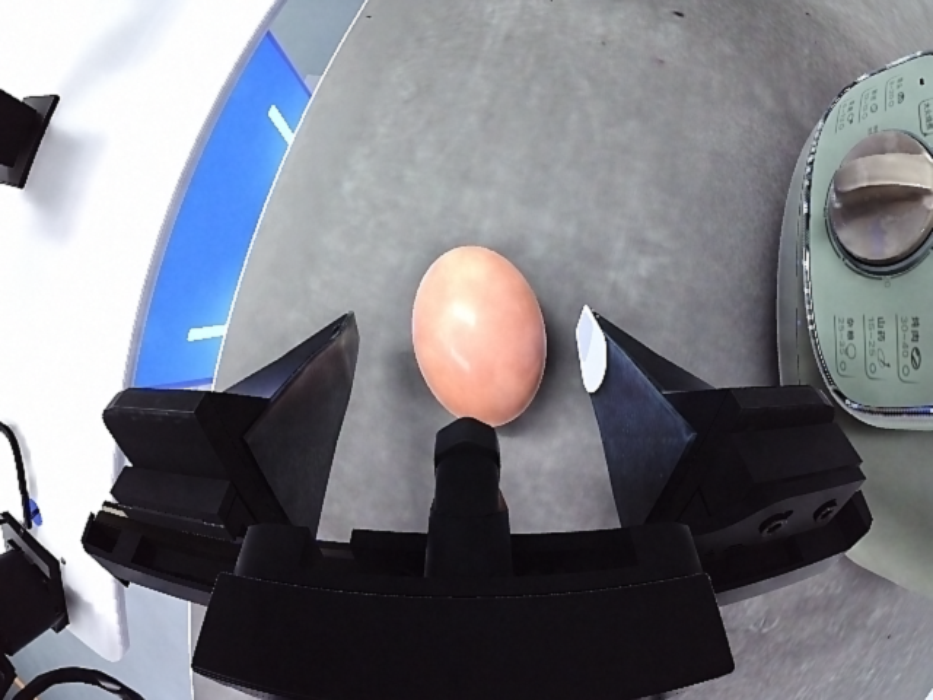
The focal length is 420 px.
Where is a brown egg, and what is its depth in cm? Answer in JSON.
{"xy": [489, 311], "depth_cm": 11.6}
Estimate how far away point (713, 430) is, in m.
0.065
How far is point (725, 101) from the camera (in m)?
0.152
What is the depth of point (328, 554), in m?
0.066
